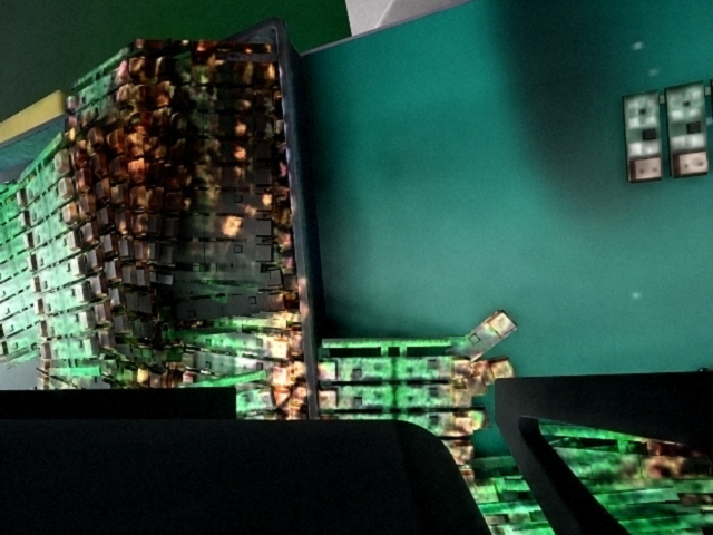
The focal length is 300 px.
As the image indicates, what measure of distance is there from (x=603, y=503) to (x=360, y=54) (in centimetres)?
20.7

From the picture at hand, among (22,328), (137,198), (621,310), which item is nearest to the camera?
(621,310)

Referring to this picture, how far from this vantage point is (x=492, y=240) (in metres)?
0.128

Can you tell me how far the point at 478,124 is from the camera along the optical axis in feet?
0.428

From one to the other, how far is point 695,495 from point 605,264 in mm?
79

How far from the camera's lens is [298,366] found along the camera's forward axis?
14.0 cm

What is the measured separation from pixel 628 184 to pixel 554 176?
0.96 inches

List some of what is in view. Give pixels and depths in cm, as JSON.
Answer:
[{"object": "circuit board strip", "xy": [648, 155], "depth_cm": 10.9}, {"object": "circuit board panel", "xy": [342, 400], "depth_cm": 13.0}]

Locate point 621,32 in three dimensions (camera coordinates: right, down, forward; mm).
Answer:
(99, -88, 113)

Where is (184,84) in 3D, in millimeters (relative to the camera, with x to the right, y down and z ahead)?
(-82, -87, 143)

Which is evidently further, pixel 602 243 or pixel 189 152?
pixel 189 152

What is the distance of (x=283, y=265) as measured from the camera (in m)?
0.151

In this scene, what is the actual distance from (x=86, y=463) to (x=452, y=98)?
0.156 m

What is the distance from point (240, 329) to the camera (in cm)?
14.9

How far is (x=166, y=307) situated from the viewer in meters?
0.151

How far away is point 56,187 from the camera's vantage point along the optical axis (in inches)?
5.58

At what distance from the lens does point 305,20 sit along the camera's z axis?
1.035m
